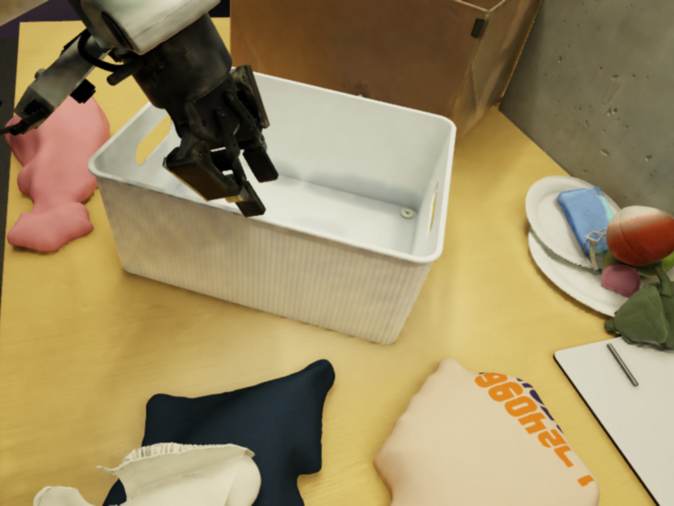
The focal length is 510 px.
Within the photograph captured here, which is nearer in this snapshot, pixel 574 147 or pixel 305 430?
pixel 305 430

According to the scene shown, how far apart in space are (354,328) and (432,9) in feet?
1.585

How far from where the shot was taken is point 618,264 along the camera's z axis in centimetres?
71.8

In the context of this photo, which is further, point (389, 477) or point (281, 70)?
point (281, 70)

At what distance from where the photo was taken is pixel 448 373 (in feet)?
1.843

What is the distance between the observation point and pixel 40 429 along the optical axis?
1.594 feet

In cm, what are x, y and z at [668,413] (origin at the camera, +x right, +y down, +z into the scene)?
(37.9, 18.4, 60.2)

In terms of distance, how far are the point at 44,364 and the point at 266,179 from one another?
0.312 metres

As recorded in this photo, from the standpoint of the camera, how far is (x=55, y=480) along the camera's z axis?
1.498 ft

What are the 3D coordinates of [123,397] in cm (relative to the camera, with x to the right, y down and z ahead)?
(-22.2, 15.0, 52.2)

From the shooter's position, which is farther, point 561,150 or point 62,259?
point 561,150

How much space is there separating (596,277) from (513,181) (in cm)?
22.8

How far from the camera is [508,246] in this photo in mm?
779

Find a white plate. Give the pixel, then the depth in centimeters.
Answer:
(543, 207), 82.0 centimeters

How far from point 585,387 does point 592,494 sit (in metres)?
0.185

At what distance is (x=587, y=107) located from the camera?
89.0 cm

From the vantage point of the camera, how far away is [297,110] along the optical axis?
2.415 ft

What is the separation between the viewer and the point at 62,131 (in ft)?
2.362
